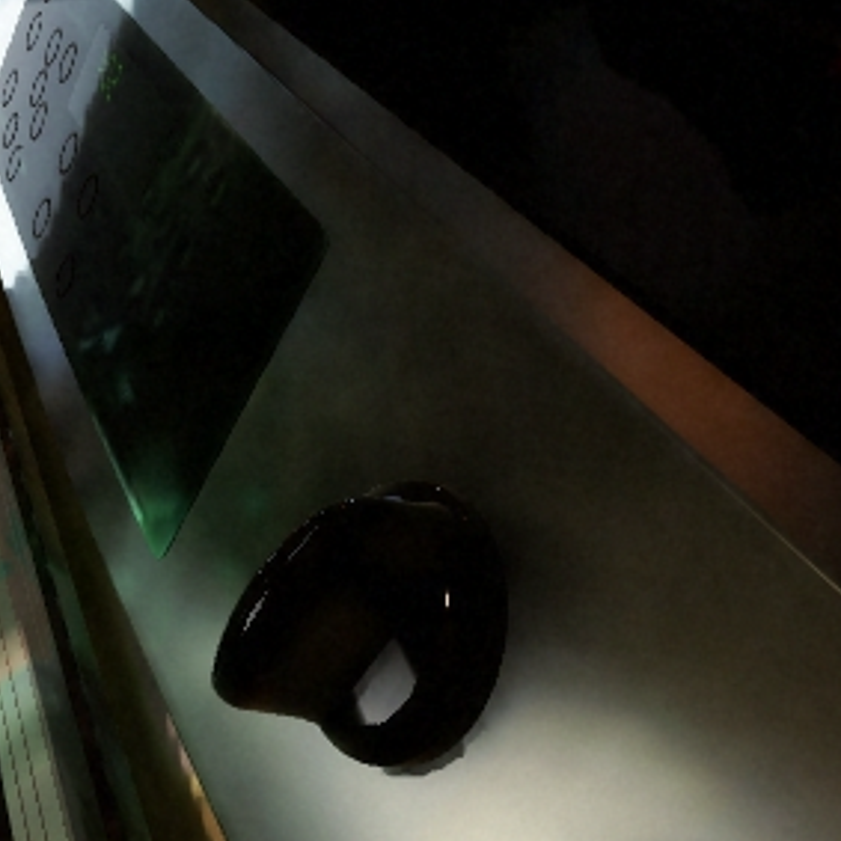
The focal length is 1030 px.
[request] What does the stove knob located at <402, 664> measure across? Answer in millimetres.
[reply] Approx. 38 mm.
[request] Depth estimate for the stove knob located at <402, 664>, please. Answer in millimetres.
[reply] Approx. 156 mm.
